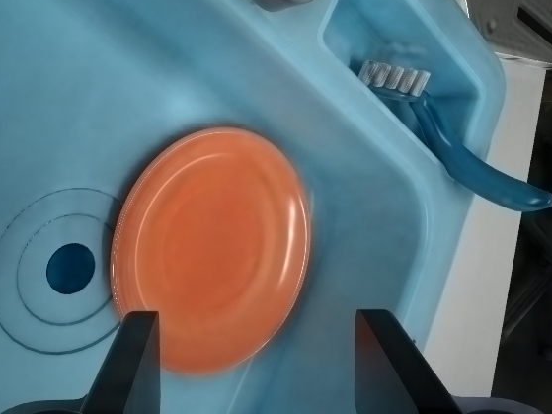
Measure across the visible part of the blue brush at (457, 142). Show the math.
Actual size ≈ 8.1 cm
Edges: (378, 63), (527, 211)
Size in the image = √((527 − 378)² + (211 − 63)²) = 210 px
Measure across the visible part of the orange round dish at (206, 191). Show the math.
Actual size ≈ 9.7 cm
Edges: (170, 371), (250, 131)
Size in the image = √((250 − 170)² + (371 − 131)²) = 253 px
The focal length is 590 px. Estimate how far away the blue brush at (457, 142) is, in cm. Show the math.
Distance from the camera = focal length × actual size ÷ size in the image = 590 × 8.1 ÷ 210 = 22.8 cm
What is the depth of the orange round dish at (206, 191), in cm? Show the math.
Distance from the camera = focal length × actual size ÷ size in the image = 590 × 9.7 ÷ 253 = 22.6 cm
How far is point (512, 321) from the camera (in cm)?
175.0
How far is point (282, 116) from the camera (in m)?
0.233
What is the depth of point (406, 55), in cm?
25.9
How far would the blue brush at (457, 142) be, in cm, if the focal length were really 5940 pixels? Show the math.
Distance from the camera = focal length × actual size ÷ size in the image = 5940 × 8.1 ÷ 210 = 229.1 cm
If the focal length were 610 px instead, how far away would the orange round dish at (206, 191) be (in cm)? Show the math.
Distance from the camera = focal length × actual size ÷ size in the image = 610 × 9.7 ÷ 253 = 23.4 cm
